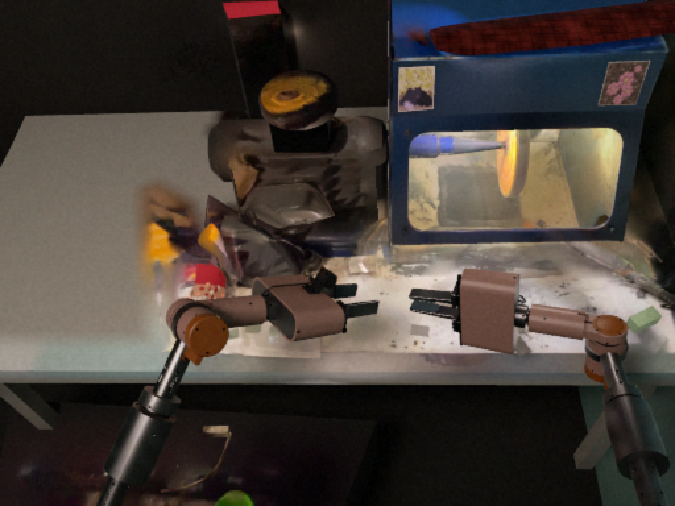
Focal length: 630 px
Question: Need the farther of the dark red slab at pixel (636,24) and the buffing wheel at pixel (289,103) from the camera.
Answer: The buffing wheel

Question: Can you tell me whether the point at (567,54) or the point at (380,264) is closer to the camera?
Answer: The point at (567,54)

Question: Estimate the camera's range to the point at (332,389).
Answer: 1882 mm

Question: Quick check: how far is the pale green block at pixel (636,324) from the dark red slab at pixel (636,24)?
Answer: 506 mm

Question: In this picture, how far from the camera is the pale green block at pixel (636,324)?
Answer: 1095 mm

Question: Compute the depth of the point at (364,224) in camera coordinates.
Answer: 1212 mm

